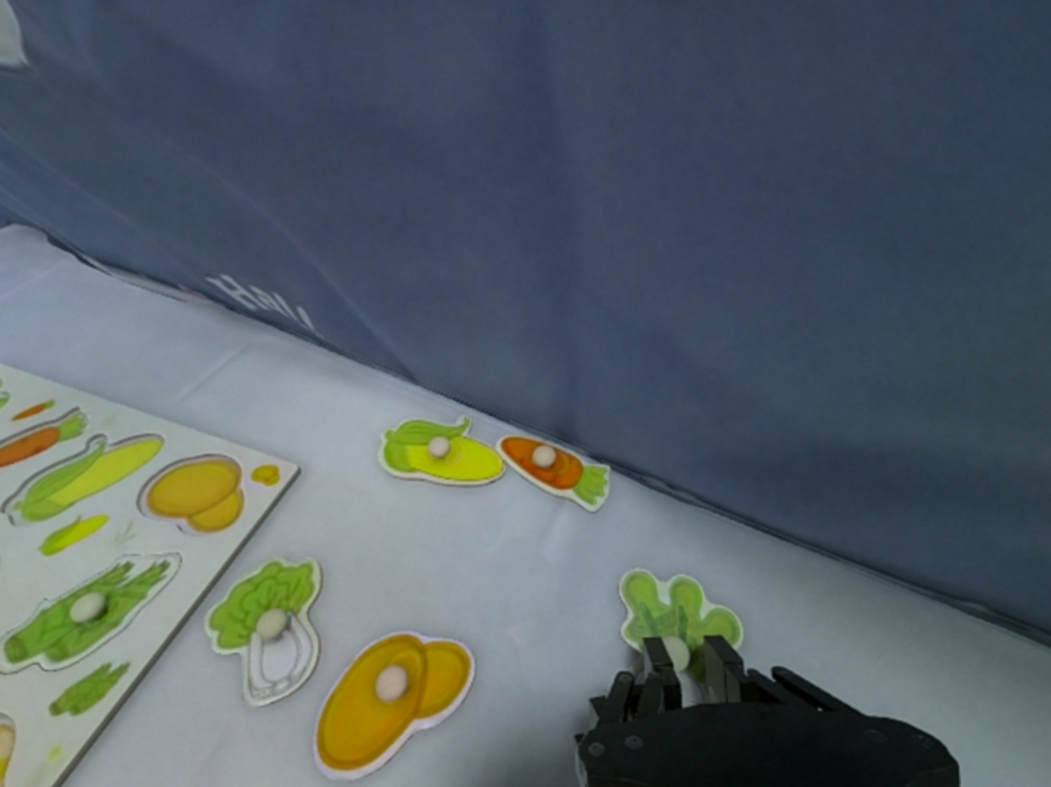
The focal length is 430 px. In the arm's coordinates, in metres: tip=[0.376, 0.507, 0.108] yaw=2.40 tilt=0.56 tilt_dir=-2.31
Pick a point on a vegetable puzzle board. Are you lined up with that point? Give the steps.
Vegetable puzzle board: at (73, 473)
Where the gripper would land: (678, 664)
Error right in the picture ≈ -0.348 m
Error up in the picture ≈ 0.111 m
Picture right, in the arm's axes = (cos(yaw), sin(yaw)) = (cos(2.40), sin(2.40)) = (-0.737, 0.675)
Picture up, in the arm's axes = (-sin(yaw), cos(yaw)) = (-0.675, -0.737)
Move = error right × picture right + error up × picture up = -0.348 × (-0.737, 0.675) + 0.111 × (-0.675, -0.737) = (0.182, -0.317) m
New position = tip + move = (0.376, 0.507) + (0.182, -0.317) = (0.558, 0.190) m
Distance to move = √(0.182² + (-0.317)²) = 0.366 m
Lined up (within 0.02 m)? 0.366 ≥ 0.02, so no
